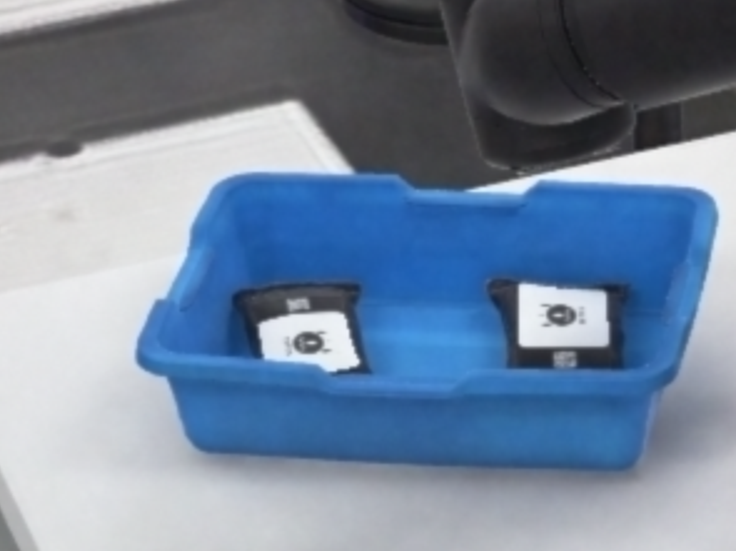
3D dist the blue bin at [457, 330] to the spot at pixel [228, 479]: 0.21 metres
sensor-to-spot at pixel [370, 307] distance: 2.48 metres
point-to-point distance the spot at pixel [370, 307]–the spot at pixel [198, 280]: 0.14 metres
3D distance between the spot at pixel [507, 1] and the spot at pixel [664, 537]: 0.54 metres
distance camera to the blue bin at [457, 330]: 2.44 metres
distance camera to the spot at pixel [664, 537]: 2.23 metres
